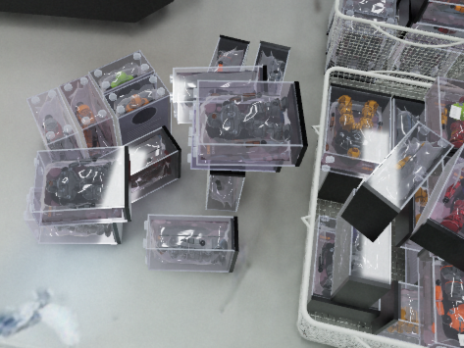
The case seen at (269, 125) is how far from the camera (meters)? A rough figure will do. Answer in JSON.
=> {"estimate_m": 0.57}
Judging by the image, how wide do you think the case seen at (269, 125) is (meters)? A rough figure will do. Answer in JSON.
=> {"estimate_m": 0.12}
